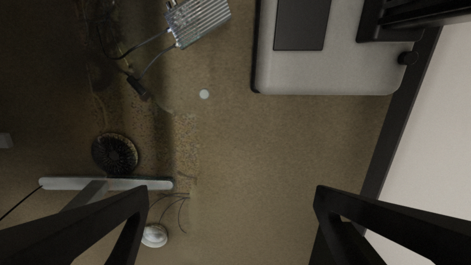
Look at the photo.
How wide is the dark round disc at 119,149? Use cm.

21.8 centimetres

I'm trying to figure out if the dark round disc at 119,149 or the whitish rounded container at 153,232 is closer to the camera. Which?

the dark round disc

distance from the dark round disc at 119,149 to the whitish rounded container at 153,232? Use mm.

523 millimetres

